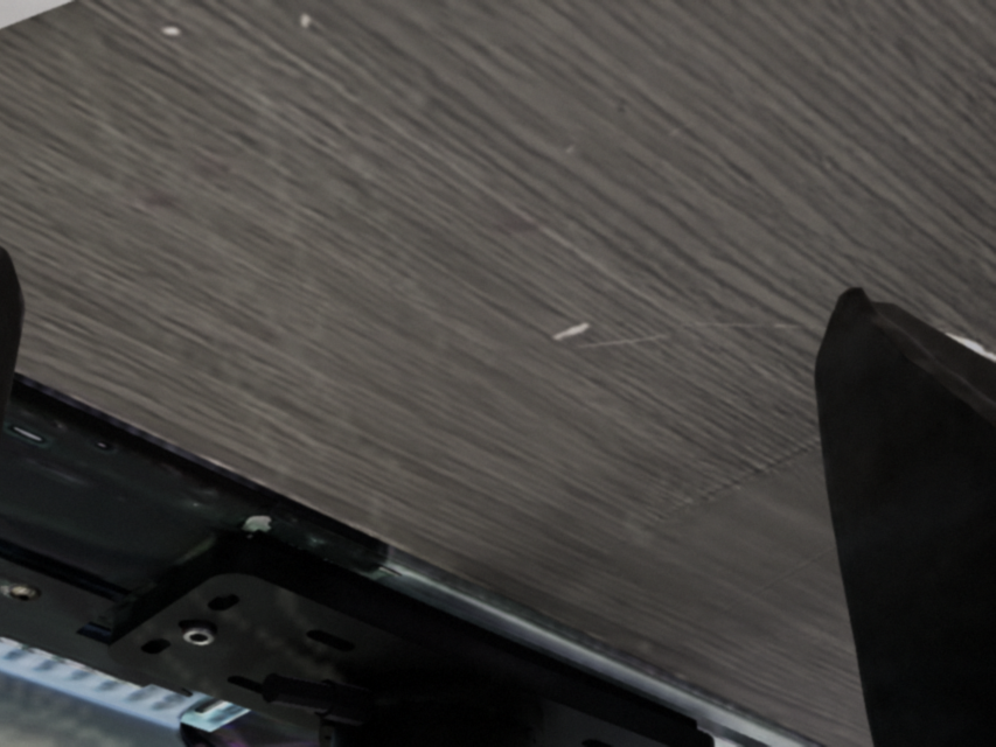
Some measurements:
Operator: Project the fingertip-to-spot at pixel (474, 60) vector onto the approach axis: how long is it (centimetres)?
Robot: ~9.3 centimetres.
Operator: So is the spot at pixel (113, 656) left of the fingers, or right of them?
Robot: Left.
Operator: How deep is the spot at pixel (113, 656) relative to the fingertips, in the gripper's pointing direction (centimetres)?
Robot: ~5.4 centimetres.
